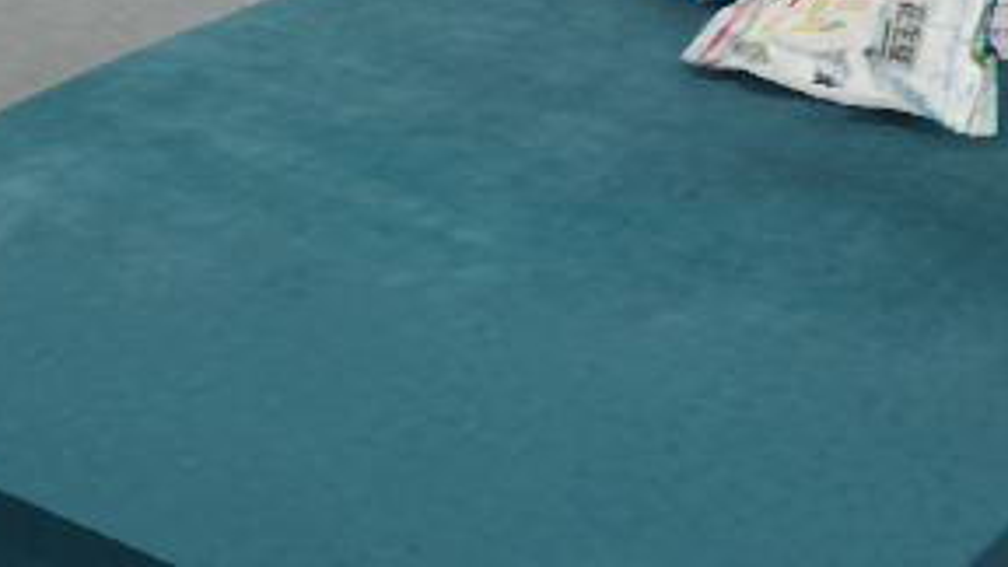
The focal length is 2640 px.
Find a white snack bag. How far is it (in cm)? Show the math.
Pixel: (834, 57)
Endpoints: (713, 17), (1000, 54)
Size in pixels = √((1000 − 713)² + (54 − 17)²) = 289 px
Actual size ≈ 19.2 cm
Depth = focal length × actual size ÷ size in pixels = 2640 × 19.2 ÷ 289 = 175.4 cm
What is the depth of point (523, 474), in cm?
126.0
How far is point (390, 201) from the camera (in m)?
1.527
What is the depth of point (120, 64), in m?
1.695
